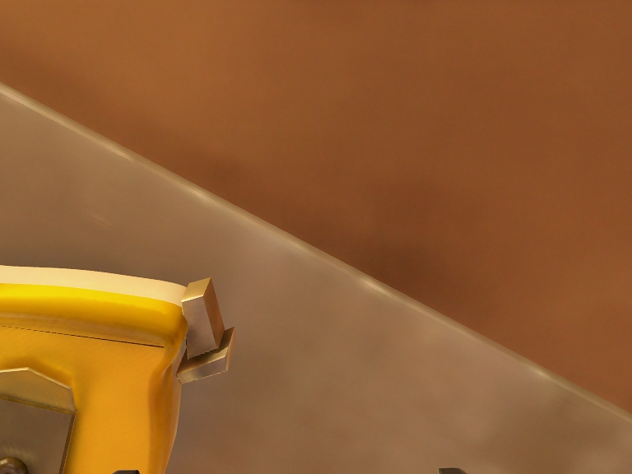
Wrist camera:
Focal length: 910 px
The camera sees point (21, 38) at a depth of 17.0 cm.
As the crow flies, point (88, 344) to point (21, 38) is 5.9 cm.
Point (88, 344) is at a depth of 15.7 cm.
